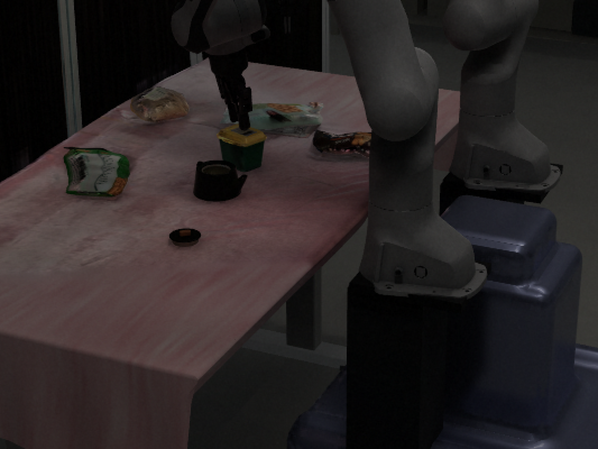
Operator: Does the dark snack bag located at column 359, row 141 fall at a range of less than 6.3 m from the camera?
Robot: yes
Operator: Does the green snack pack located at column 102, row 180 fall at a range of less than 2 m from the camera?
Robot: no
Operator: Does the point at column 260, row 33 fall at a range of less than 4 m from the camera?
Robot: yes
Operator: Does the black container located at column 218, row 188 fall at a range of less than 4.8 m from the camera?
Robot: yes
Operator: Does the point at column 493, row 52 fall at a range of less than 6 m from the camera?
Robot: yes
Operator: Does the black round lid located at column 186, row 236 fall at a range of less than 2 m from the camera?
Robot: no
